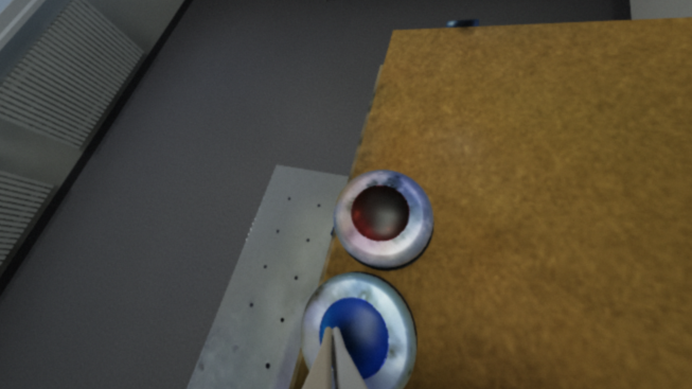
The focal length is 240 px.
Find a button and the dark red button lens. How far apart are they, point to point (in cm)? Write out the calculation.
Button: at (397, 317), depth ≈ 13.9 cm
Dark red button lens: at (382, 206), depth ≈ 16.3 cm
Offset in the image plane ≈ 6.1 cm
Depth offset = 16.3 − 13.9 = 2.4 cm
Straight-line distance = √(offset in the image plane² + depth offset²) = √(6.1² + 2.4²) = 6.6 cm
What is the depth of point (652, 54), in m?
0.185
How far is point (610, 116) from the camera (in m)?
0.178
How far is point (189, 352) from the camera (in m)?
1.446
